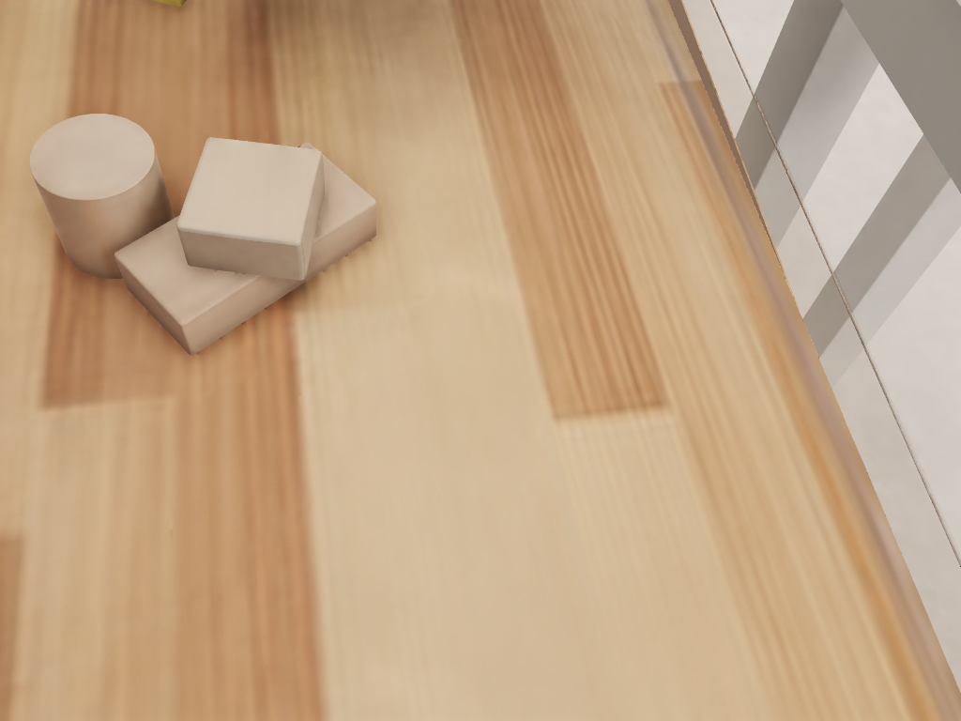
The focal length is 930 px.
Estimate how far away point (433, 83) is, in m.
0.284
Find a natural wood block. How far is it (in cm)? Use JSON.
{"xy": [264, 191], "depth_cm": 21.7}
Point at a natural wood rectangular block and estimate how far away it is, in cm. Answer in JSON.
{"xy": [198, 304], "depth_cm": 21.6}
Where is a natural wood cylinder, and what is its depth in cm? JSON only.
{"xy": [103, 160], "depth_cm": 21.7}
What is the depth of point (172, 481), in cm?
20.6
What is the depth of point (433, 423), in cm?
22.0
